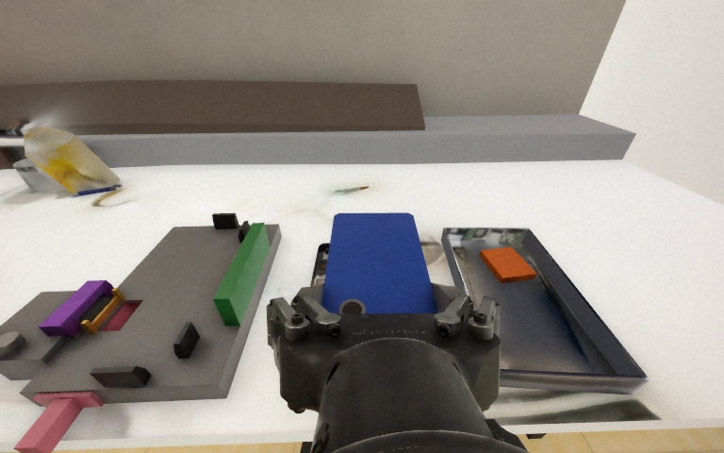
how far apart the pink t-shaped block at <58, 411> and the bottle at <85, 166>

16.7 inches

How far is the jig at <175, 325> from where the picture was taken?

8.6 inches

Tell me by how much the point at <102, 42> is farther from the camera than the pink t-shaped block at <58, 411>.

14.8 inches

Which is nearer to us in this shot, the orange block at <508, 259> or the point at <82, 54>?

The orange block at <508, 259>

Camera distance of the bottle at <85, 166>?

17.3 inches

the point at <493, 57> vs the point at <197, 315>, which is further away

The point at <493, 57>

